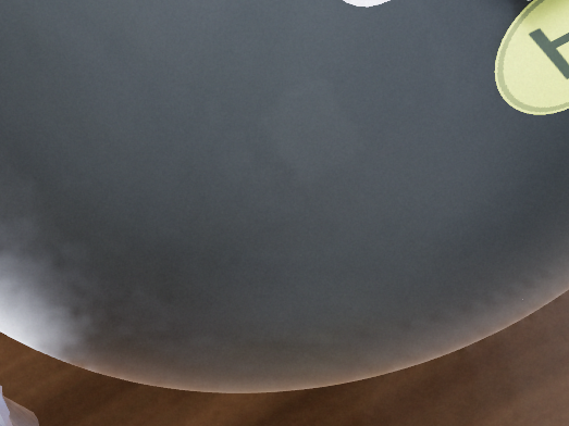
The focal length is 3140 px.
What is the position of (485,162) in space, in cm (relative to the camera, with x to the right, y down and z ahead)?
(3.6, -0.9, 56.0)

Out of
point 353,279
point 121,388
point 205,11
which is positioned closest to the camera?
point 205,11

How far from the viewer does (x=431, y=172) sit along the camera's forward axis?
0.557m

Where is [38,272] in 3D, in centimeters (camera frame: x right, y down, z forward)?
(-4.6, 1.1, 58.8)

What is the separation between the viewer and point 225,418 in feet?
2.450

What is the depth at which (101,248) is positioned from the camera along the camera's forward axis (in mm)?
573

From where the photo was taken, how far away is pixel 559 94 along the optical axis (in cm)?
55.8

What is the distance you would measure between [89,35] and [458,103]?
2.59 inches

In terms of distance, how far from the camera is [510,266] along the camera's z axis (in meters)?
0.584

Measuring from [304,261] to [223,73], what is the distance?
0.044 m

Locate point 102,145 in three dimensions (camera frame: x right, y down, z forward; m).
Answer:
(-0.032, -0.012, 0.554)

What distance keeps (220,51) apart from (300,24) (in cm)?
1.5

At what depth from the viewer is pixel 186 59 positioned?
0.540m

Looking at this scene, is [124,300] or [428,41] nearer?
[428,41]

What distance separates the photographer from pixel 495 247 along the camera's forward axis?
57.7 cm

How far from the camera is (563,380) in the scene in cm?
75.5

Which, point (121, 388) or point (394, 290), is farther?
point (121, 388)

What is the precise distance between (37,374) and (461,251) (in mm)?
202

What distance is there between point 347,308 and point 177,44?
6.8 centimetres

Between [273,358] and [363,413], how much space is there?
0.156 metres

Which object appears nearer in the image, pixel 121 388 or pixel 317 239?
pixel 317 239

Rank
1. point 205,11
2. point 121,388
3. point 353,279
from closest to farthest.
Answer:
point 205,11 < point 353,279 < point 121,388

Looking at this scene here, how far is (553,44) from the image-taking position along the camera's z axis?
0.553m
